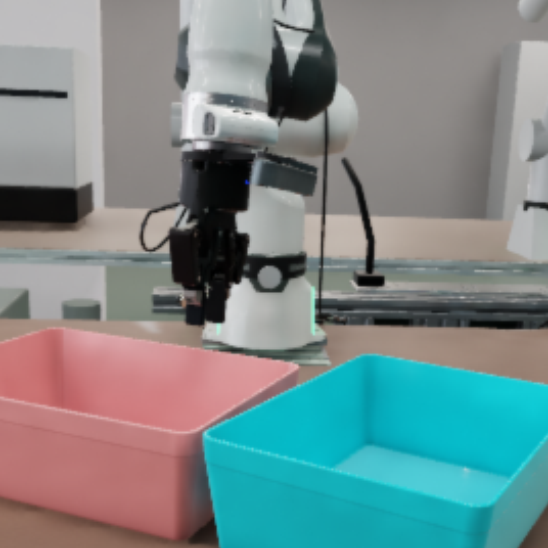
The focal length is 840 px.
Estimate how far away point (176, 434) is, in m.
0.677
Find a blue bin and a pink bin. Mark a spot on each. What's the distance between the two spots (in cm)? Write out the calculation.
Blue bin: at (362, 448), depth ≈ 93.6 cm
Pink bin: at (19, 416), depth ≈ 73.8 cm
Offset across the image ≈ 32.0 cm
Depth offset = 93.6 − 73.8 = 19.8 cm
Total distance = √(offset across the image² + depth offset²) = √(32.0² + 19.8²) = 37.6 cm
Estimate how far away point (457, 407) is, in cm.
89.5
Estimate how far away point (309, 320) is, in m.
1.301
